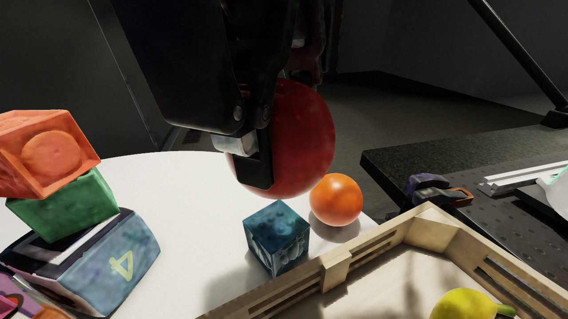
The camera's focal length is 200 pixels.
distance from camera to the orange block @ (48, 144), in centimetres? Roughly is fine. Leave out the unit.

15

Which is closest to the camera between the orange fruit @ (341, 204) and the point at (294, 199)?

orange fruit @ (341, 204)

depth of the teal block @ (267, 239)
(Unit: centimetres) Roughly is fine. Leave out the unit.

21

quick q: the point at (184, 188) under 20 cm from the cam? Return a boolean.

False

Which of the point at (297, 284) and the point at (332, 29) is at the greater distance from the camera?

point at (297, 284)

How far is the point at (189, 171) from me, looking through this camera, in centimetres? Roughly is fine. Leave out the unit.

40

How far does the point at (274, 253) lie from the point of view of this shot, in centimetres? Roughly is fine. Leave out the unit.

19

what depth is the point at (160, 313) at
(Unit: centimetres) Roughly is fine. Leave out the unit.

20

